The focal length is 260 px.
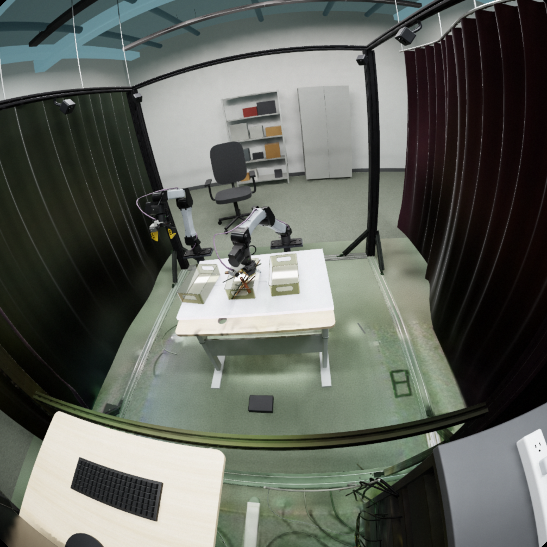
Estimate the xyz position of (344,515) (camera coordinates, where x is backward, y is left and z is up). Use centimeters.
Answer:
(-89.1, -35.4, -121.0)

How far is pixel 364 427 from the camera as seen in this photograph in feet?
4.182

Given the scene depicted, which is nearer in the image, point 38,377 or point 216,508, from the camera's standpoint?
point 216,508

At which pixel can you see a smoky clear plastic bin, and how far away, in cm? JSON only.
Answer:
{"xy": [278, 274], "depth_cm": 147.1}

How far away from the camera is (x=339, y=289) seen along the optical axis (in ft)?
7.322

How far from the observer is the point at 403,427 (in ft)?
2.011

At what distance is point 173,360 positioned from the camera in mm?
1816

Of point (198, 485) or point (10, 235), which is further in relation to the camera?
point (10, 235)

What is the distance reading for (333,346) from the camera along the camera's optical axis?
1.772m

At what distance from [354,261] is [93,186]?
8.137ft

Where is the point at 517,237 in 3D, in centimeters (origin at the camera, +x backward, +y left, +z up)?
(-79.7, -106.9, 15.9)

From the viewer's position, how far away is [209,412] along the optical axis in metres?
1.472

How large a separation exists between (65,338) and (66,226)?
31.43 inches

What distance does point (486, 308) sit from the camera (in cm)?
104.6

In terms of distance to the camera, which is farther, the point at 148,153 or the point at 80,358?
the point at 148,153

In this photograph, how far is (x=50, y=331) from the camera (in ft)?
4.114

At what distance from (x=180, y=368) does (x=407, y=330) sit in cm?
168.8

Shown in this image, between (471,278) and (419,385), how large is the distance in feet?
2.400
